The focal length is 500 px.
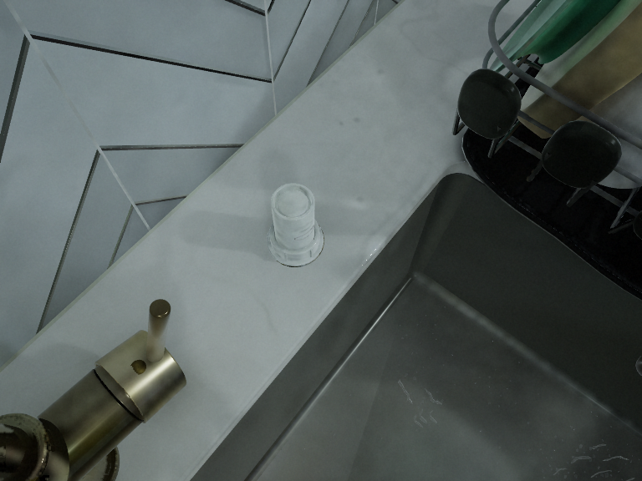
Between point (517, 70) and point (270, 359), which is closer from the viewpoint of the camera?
point (517, 70)

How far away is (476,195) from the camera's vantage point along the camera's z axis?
1.504 feet

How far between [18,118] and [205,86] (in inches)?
5.09

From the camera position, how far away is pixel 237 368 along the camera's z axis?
0.348m

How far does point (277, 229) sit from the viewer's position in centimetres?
35.4

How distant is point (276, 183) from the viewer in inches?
16.38

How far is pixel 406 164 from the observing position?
427mm

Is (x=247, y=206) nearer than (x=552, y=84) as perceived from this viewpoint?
No

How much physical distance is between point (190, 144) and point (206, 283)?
10.4 centimetres

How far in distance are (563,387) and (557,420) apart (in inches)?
1.53

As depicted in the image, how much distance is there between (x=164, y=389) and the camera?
28.3cm

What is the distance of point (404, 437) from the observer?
0.553 m

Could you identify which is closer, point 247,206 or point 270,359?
point 270,359

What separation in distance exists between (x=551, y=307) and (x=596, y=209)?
0.139 m

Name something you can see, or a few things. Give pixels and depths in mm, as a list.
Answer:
- dish rack [595, 150]: 267 mm

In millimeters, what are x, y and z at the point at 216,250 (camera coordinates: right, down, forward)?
(-81, 8, 388)

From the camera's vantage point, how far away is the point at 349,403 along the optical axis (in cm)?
56.6

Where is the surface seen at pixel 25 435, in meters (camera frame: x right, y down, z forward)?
(-0.140, 0.092, 0.236)
